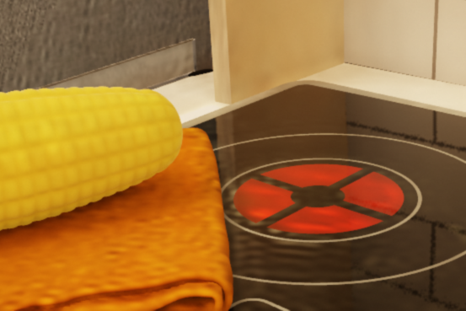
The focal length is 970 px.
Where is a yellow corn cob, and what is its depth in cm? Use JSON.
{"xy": [15, 163], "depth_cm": 24.5}
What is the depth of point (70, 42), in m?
0.557
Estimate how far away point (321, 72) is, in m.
0.423
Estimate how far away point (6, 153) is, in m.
0.245
